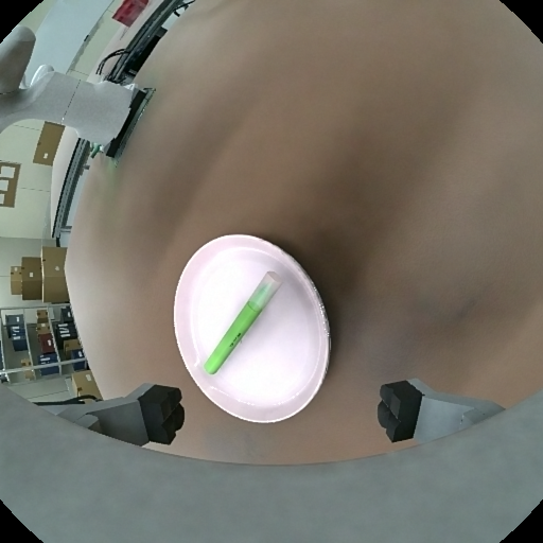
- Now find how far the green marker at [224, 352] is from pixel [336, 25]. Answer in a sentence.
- Pixel [336, 25] and the green marker at [224, 352] sit about 40.4 cm from each other.
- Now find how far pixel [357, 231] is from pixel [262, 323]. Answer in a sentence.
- Pixel [262, 323] and pixel [357, 231] sit about 11.8 cm from each other.
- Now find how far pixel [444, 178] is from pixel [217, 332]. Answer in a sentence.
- Pixel [217, 332] and pixel [444, 178] sit about 26.0 cm from each other.
